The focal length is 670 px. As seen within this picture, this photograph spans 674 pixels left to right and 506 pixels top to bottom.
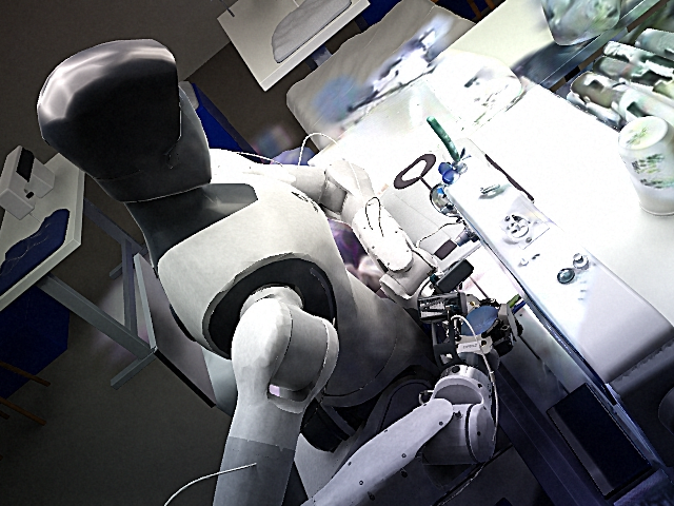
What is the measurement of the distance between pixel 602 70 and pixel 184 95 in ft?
2.991

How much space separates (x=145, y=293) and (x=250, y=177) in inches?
10.21

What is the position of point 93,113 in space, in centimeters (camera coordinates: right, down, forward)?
(-31.0, -17.7, 85.9)

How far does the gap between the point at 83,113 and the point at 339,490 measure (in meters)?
0.575

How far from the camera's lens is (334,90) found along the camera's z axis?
7.123 ft

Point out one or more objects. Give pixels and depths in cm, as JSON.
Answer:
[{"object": "black rectangular slab", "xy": [586, 408], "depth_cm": 96.7}, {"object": "white cylindrical container", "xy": [656, 181], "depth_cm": 105.8}]

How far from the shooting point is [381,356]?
1.243m

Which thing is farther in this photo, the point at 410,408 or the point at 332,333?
the point at 410,408

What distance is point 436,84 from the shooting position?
178.5cm

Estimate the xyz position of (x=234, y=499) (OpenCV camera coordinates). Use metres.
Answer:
(-0.129, 0.309, 0.841)

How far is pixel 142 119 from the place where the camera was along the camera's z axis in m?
0.887

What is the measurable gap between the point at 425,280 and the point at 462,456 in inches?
15.63

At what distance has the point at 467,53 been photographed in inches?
70.15

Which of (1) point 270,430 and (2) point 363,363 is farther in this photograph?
(2) point 363,363

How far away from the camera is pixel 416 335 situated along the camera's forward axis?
131.0 centimetres

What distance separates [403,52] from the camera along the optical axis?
2.017m

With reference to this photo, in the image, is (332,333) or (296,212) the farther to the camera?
(296,212)

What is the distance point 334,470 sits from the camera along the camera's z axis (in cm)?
139.4
